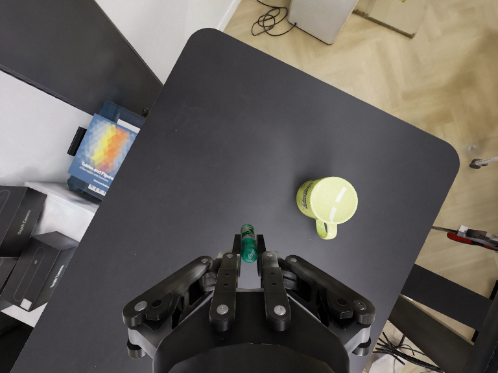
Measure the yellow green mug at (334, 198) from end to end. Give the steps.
Real size ≈ 9.3 cm
Edges: (310, 216), (352, 185)
Apparent size = √((352 - 310)² + (216 - 185)²) = 52 px
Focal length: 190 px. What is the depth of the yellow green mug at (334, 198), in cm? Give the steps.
Distance = focal length · real size / apparent size = 190 · 9.3 / 52 = 34.0 cm
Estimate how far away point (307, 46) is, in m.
1.203
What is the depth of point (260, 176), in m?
0.425
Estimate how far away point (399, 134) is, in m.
0.426
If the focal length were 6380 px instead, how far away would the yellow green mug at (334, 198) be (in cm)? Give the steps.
Distance = focal length · real size / apparent size = 6380 · 9.3 / 52 = 1141.0 cm
